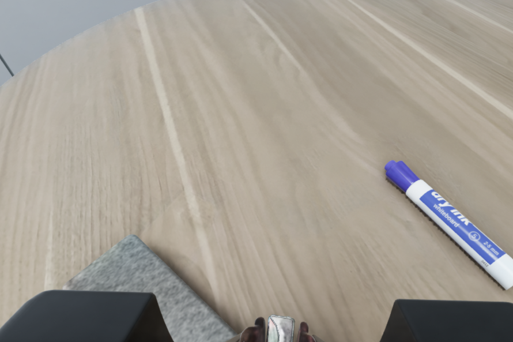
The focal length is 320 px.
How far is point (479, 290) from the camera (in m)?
0.216
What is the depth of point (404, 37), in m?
0.459
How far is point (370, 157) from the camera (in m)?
0.300
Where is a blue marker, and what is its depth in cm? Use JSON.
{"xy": [459, 229], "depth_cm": 23.0}
